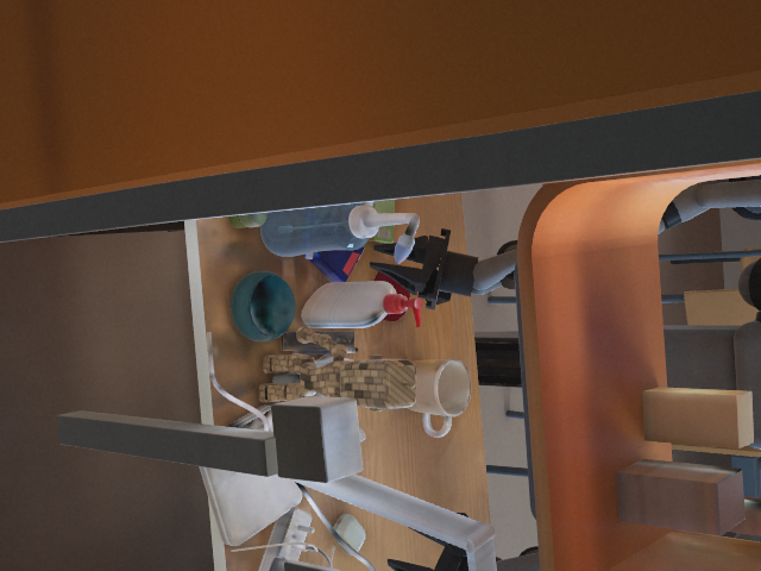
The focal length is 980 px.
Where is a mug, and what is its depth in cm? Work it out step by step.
Location: (433, 394)
Endpoints: (434, 437), (445, 359)
Apparent span = sqrt((445 - 434)^2 + (437 - 359)^2) = 79 px
Real span: about 12.3 cm
Distance from the camera = focal length * real span / apparent span = 980 * 12.3 / 79 = 152.6 cm
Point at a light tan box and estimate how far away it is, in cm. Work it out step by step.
Location: (703, 414)
Endpoints: (643, 415), (752, 420)
Apparent span = sqrt((752 - 643)^2 + (420 - 415)^2) = 109 px
Real span: about 10.7 cm
Distance from the camera = focal length * real span / apparent span = 980 * 10.7 / 109 = 96.2 cm
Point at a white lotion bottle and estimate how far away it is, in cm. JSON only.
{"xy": [343, 309], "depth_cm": 130.1}
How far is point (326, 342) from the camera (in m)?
1.237
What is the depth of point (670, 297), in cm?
252.5
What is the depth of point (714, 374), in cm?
157.0
